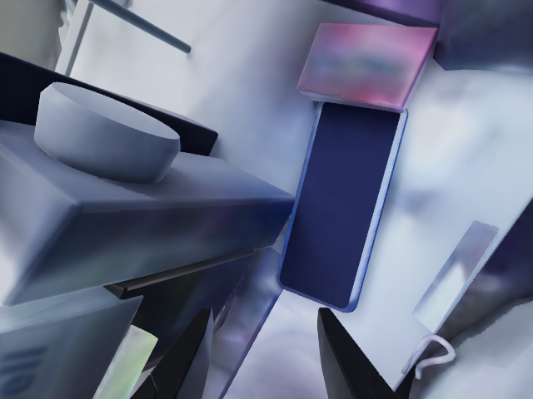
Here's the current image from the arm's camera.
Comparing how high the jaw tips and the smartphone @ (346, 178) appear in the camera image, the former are lower.
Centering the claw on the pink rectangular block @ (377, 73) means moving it 8 centimeters to the right and 7 centimeters up.
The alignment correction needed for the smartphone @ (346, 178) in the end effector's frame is 7 centimeters to the right and 1 centimeter down.
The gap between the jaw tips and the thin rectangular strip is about 18 centimeters.
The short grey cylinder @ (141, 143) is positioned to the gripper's left.
